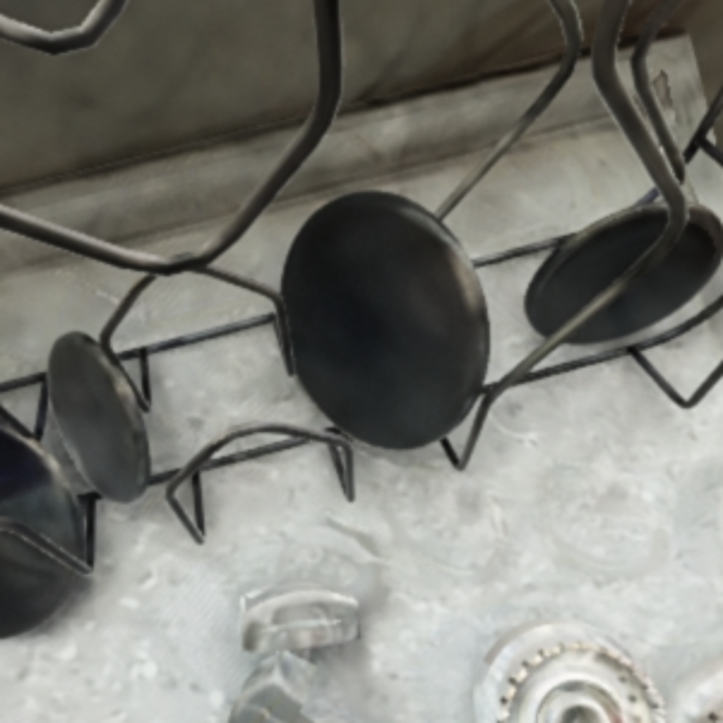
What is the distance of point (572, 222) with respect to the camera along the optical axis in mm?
262

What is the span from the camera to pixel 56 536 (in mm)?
179

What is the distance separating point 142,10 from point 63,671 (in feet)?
0.81

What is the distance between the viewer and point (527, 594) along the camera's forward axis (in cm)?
22.8

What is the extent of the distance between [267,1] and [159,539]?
0.20 meters

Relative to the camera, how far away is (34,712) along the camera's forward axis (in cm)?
18.5

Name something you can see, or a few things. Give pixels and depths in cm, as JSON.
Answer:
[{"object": "small black burner cap", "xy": [104, 423], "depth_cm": 17.3}, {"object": "large black burner cap", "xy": [368, 330], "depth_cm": 19.0}]

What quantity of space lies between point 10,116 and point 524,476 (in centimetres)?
24.8

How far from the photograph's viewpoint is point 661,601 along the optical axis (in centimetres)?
23.7

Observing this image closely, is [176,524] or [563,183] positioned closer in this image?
[176,524]

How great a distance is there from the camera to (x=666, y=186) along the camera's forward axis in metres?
0.12

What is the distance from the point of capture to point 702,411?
10.05 inches

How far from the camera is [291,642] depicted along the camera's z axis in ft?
0.61

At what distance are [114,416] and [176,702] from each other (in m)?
0.12

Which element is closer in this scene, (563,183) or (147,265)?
(147,265)

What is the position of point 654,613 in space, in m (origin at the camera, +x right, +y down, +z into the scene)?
(0.117, 0.109, 0.235)

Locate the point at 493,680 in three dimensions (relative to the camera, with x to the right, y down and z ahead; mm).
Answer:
(47, 129, 209)
